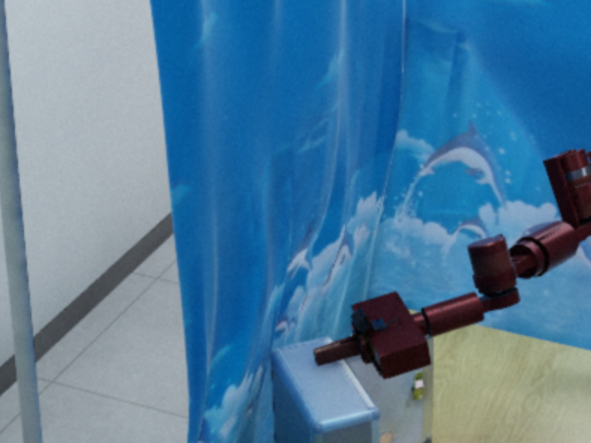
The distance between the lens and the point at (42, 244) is 360 centimeters.
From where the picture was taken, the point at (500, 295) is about 191 centimeters away.
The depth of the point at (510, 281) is 190 centimeters.
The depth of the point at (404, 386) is 205 centimeters.
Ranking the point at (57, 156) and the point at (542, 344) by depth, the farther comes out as the point at (57, 156).
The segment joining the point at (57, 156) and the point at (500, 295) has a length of 194 centimeters.
